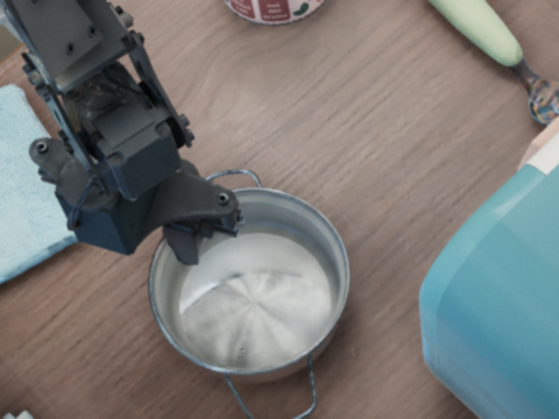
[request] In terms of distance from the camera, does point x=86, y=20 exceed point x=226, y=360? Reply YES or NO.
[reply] NO.
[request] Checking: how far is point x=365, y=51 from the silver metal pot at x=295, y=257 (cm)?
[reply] Approximately 12.7 centimetres.
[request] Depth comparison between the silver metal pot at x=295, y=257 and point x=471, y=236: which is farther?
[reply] The silver metal pot at x=295, y=257.
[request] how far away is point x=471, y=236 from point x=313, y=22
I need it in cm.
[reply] Approximately 26.4 centimetres.
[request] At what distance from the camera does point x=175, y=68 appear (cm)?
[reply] Approximately 96.1 centimetres.
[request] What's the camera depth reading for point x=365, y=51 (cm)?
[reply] Approximately 95.5 centimetres.
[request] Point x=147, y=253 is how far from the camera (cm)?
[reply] Approximately 91.5 centimetres.
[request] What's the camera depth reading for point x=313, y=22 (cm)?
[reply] Approximately 96.5 centimetres.
